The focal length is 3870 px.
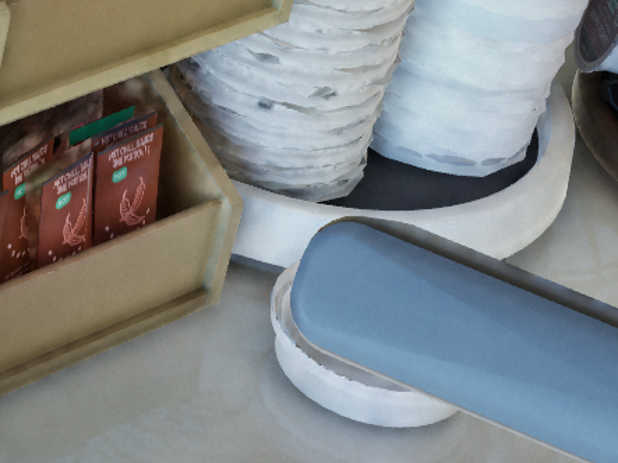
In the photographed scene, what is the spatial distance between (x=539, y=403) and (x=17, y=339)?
0.645 meters

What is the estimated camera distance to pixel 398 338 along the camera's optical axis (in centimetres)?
81.2

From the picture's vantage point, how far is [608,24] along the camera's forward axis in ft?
5.434

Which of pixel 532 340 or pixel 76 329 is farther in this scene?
pixel 76 329

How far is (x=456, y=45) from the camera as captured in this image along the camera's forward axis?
1555 mm

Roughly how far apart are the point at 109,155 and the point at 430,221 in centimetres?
15.3

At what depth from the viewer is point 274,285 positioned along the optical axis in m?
1.492

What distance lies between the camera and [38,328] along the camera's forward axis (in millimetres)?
1433

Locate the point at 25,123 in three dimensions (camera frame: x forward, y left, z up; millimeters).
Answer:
(1443, 105, 40)

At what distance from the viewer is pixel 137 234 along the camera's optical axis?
1.452 metres

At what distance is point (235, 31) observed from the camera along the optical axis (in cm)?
141.8

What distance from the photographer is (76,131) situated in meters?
1.438

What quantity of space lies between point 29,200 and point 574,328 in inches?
25.26

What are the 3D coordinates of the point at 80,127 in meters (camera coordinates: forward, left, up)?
(1.439, 0.085, 0.039)

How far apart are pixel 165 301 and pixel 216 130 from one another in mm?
76

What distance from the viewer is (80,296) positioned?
1443 mm

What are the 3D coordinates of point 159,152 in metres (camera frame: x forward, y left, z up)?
(1.469, 0.057, 0.030)

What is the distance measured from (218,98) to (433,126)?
10.4cm

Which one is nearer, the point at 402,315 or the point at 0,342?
the point at 402,315

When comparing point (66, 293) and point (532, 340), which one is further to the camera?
point (66, 293)
